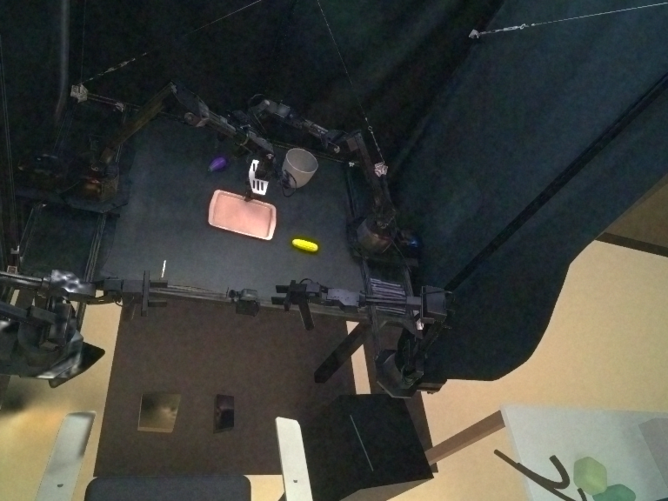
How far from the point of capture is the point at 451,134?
68.50 inches

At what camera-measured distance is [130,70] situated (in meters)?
1.684

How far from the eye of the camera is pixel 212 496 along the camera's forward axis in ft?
4.696

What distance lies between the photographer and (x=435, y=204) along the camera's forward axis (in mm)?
1880

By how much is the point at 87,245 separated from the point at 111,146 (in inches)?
11.25

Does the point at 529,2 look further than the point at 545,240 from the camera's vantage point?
Yes

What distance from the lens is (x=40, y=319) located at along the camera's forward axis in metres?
1.051

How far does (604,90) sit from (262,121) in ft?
3.872

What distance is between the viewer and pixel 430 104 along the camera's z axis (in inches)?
74.71

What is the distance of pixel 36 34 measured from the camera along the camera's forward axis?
50.21 inches

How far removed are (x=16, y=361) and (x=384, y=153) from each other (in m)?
1.513

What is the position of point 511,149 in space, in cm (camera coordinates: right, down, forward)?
(55.5, -31.6, 154.3)

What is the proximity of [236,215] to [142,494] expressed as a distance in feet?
2.850

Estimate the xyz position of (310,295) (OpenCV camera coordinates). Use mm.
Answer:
(-61, 114, 1258)

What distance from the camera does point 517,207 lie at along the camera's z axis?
1.418 meters

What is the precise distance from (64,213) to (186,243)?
1.133 ft

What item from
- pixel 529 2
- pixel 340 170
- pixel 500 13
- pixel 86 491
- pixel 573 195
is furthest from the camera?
pixel 340 170

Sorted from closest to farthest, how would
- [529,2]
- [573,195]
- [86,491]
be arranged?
[573,195]
[86,491]
[529,2]

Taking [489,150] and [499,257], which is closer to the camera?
[499,257]

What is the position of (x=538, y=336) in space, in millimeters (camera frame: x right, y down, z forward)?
(558, 233, 1346)

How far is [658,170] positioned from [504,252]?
0.467m

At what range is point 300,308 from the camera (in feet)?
4.287

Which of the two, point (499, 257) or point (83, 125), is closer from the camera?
point (499, 257)
